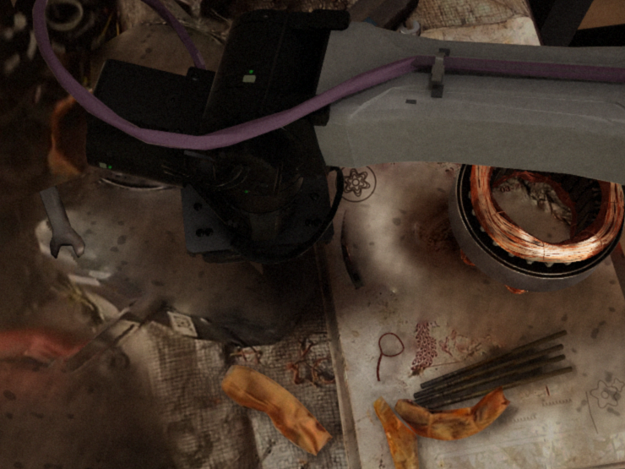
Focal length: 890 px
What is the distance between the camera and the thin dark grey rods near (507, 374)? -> 67.4 centimetres
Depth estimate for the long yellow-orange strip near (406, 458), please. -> 64.7 centimetres
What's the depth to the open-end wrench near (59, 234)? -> 71.1 centimetres
